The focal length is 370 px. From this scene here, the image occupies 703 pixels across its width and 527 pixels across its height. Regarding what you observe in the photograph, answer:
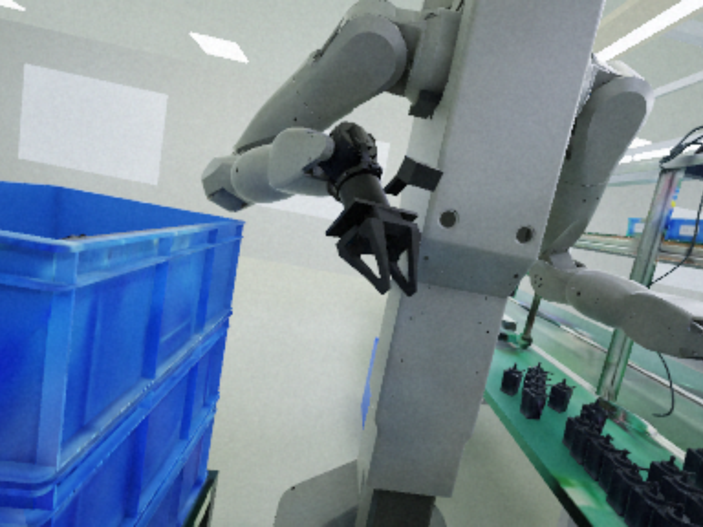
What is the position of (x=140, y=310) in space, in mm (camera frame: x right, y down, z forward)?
(-215, 48, 391)

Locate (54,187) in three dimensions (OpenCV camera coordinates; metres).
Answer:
(-0.510, -0.132, 0.668)

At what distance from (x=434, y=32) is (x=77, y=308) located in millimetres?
577

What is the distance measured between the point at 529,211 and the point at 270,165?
41.1cm

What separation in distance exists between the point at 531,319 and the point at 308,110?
49.04 inches

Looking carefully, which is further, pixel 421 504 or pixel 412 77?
pixel 421 504

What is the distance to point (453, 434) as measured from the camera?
646 mm

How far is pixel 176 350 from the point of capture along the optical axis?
0.504 meters

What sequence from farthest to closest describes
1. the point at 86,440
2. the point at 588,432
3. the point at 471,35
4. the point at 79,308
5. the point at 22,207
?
the point at 588,432
the point at 22,207
the point at 471,35
the point at 86,440
the point at 79,308

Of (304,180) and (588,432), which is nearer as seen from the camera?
(304,180)

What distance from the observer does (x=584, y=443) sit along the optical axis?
726 mm

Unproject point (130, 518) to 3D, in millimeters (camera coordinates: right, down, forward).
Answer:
(-257, 300, 448)

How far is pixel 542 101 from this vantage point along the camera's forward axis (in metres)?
0.505

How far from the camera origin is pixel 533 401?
88.3 cm

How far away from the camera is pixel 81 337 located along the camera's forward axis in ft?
1.002

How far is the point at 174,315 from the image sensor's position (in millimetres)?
485

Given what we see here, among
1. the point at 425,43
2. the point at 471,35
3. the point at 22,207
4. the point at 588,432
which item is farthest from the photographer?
the point at 588,432

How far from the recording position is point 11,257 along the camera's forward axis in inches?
10.26

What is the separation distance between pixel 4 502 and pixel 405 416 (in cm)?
50.7

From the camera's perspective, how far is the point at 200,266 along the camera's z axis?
54.2 cm

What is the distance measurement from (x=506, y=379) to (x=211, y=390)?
2.545 ft

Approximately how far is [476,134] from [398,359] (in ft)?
1.244
